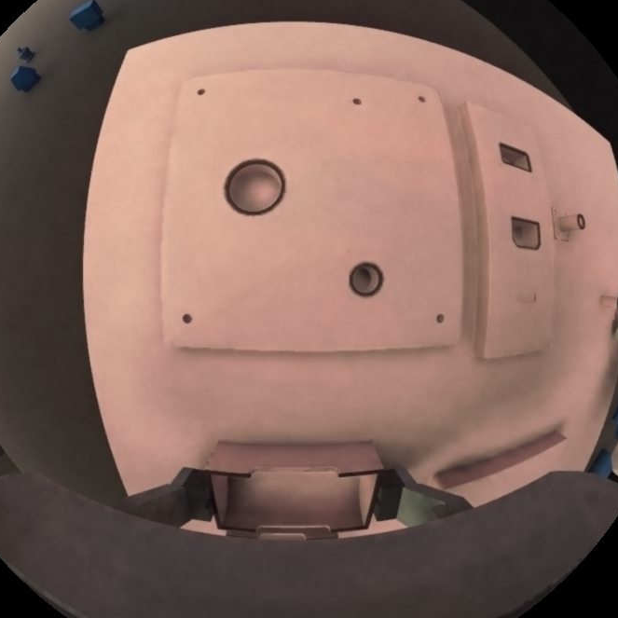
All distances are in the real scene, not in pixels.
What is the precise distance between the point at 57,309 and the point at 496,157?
0.238m

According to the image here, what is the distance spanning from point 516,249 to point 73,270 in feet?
0.711

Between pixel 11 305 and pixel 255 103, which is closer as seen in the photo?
pixel 255 103

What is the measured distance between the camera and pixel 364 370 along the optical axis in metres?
0.101

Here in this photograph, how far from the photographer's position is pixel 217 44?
0.080 metres

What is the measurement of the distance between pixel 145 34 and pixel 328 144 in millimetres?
163

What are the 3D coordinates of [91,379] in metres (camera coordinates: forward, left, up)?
(0.113, 0.120, -0.041)

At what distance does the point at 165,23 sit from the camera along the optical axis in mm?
84

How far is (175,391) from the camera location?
0.098m

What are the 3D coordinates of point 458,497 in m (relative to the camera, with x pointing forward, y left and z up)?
(0.069, -0.053, -0.066)

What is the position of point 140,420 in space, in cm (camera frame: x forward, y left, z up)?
(9.9, 7.5, -5.2)

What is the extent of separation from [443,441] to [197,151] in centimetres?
16.2

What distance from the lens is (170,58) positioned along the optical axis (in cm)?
7.9

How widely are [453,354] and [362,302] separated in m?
0.051

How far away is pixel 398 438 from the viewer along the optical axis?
106 millimetres

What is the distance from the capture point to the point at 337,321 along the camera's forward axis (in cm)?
8.9

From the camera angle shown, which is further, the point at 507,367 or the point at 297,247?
the point at 507,367

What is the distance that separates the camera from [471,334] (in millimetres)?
103

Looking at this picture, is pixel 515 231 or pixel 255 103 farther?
pixel 515 231

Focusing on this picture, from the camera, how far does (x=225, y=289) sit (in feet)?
0.282

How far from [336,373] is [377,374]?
0.053 ft
